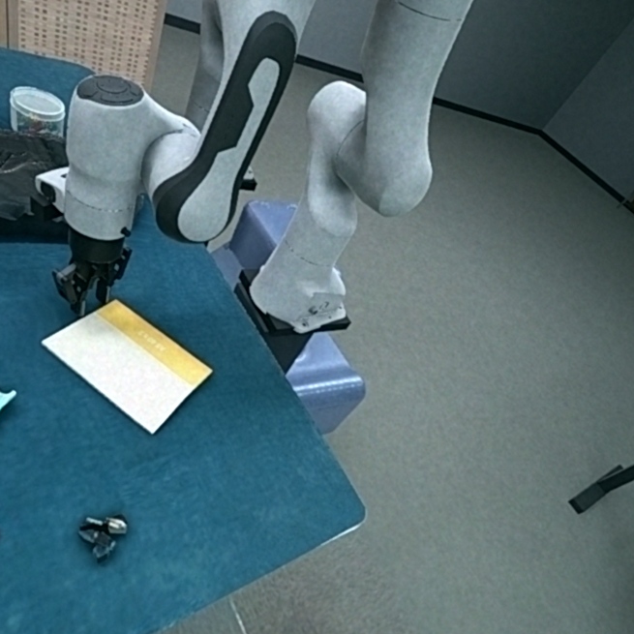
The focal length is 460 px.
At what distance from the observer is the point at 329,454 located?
2.505 ft

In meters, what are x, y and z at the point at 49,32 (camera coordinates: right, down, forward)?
(-0.882, -0.912, 1.572)

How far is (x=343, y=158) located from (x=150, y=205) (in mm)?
490

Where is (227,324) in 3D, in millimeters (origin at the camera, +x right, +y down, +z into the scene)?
(-175, 20, 874)

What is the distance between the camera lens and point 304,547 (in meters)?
0.619

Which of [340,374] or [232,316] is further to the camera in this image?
[340,374]

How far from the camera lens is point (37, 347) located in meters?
0.648

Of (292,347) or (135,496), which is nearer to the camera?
(135,496)

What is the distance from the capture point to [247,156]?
551 mm

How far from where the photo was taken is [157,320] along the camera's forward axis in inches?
31.36

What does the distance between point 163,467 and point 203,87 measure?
2.812 feet

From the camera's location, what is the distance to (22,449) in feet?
1.748

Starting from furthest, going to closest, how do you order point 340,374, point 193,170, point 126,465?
point 340,374 > point 126,465 > point 193,170

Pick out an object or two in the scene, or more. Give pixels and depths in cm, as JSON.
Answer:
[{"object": "dark angular chunks", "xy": [105, 543], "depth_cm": 48.6}]

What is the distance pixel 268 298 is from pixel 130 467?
43.8 cm

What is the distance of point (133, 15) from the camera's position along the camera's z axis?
1683mm

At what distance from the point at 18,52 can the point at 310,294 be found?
3.429ft

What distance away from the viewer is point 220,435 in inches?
27.09
